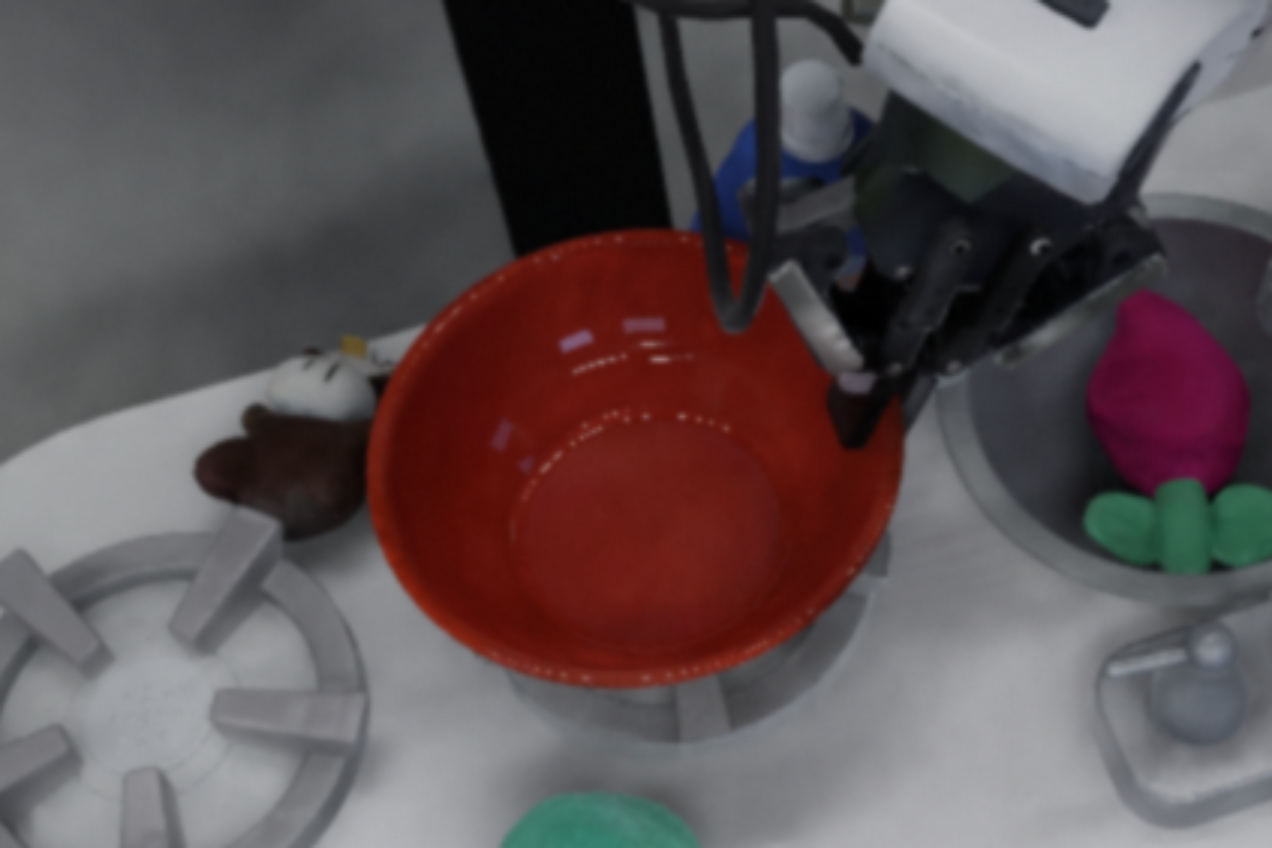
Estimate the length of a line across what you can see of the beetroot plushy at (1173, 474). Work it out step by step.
Physical span ≈ 9.4 cm
Edges: (1115, 333), (1211, 567)
Span in the image = √((1211 - 1115)² + (567 - 333)²) = 253 px
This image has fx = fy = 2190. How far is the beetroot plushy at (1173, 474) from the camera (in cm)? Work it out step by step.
Depth = focal length · physical span / span in the image = 2190 · 9.4 / 253 = 81.4 cm
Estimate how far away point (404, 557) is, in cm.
62.9
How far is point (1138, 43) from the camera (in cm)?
48.3
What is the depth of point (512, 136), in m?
1.010
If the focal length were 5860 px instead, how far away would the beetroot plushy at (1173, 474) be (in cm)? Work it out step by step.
Depth = focal length · physical span / span in the image = 5860 · 9.4 / 253 = 217.7 cm
